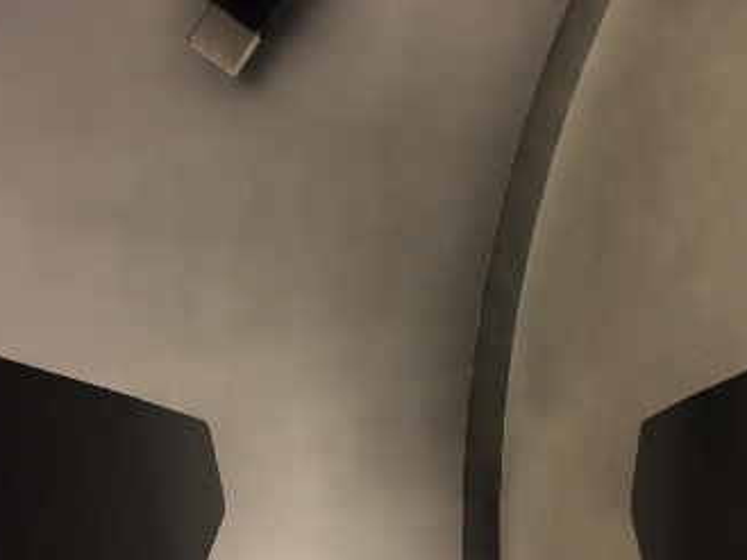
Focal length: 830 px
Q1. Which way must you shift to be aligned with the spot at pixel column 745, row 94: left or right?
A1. The spot at pixel column 745, row 94 is positioned to the gripper's right.

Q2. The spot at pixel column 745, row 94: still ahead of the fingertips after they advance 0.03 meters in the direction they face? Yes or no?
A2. Yes

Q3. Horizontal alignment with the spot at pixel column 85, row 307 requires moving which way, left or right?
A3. In this image, the spot at pixel column 85, row 307 sits on the gripper's left.

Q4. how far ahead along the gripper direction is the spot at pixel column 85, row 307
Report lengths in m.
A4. The along-axis distance from the fingertips to the spot at pixel column 85, row 307 works out to 0.030 meters.

